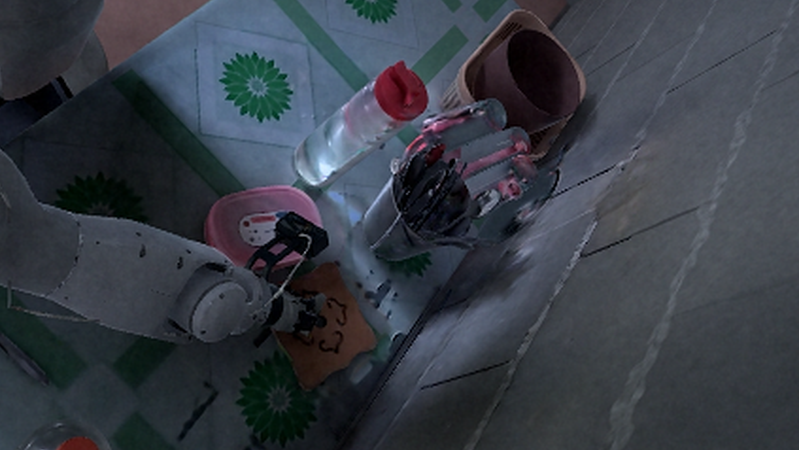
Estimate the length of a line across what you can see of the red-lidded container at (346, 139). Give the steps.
Real size ≈ 7.5 cm
Endpoints: (328, 117), (362, 158)
Size in the image = √((362 - 328)² + (158 - 117)²) = 53 px
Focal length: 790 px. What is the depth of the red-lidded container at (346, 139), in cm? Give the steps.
Distance from the camera = focal length × real size / size in the image = 790 × 7.5 / 53 = 111.8 cm
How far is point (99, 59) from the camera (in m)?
1.418
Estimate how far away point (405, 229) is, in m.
1.127
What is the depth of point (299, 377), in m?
1.079
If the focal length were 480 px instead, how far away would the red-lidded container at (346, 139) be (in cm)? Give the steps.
Distance from the camera = focal length × real size / size in the image = 480 × 7.5 / 53 = 67.9 cm
